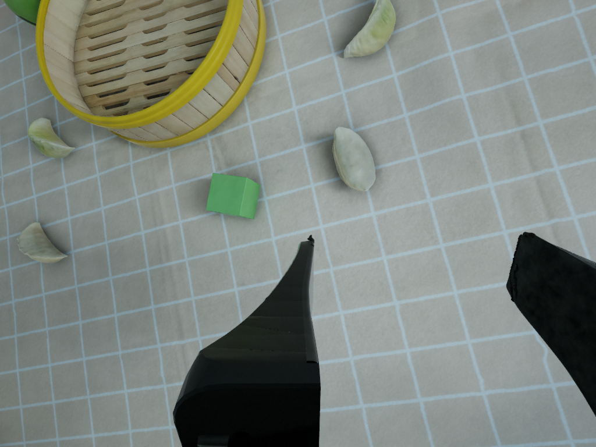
[INFO] dist the green dumpling located at (372, 38) to the white dumpling located at (359, 160): 0.109 meters
[INFO] range to the point at (96, 181): 0.362 meters
[INFO] measured depth of the green cube block located at (236, 193): 0.280 meters
[INFO] further back: the point at (561, 333) or the point at (545, 121): the point at (545, 121)
[INFO] the green cube block located at (236, 193)–the yellow rimmed bamboo steamer basket located at (181, 114) distance: 0.090 meters
[INFO] 3D dist the point at (454, 359) to the point at (400, 276): 0.077 meters
[INFO] depth reading for the yellow rimmed bamboo steamer basket located at (181, 114): 0.291 meters
